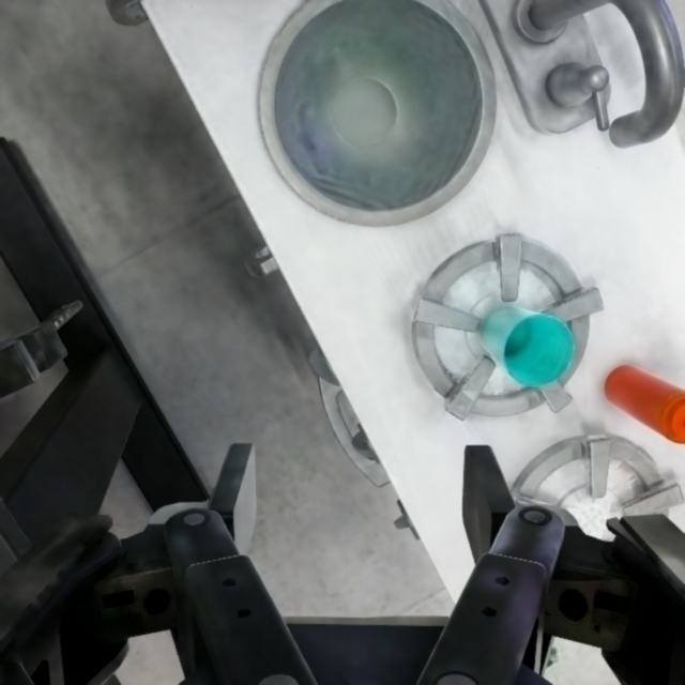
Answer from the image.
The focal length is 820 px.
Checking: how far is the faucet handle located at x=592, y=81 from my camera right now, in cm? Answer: 51.3 centimeters.
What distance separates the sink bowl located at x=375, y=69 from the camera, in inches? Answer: 24.2 inches.
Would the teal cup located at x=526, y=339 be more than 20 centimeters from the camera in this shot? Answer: Yes.
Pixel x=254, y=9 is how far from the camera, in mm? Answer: 539 millimeters.
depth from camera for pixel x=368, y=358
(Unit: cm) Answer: 59.8 centimeters.
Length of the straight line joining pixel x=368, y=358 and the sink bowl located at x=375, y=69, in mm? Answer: 217 millimeters.
